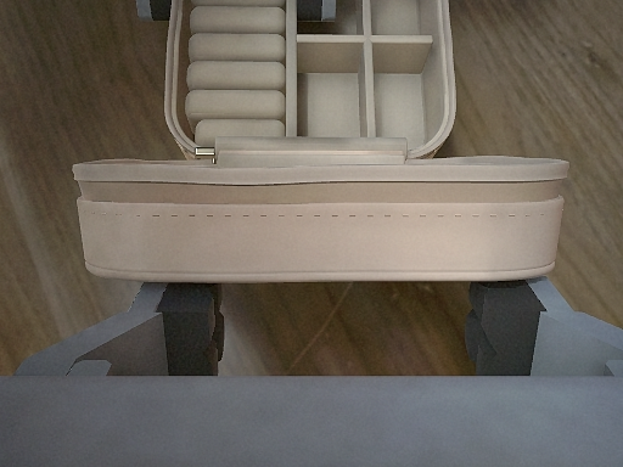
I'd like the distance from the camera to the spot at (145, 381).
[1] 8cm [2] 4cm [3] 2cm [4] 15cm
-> 1
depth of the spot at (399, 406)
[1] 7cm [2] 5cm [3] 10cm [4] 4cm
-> 1
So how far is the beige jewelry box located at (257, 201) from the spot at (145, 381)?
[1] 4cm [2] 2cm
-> 1
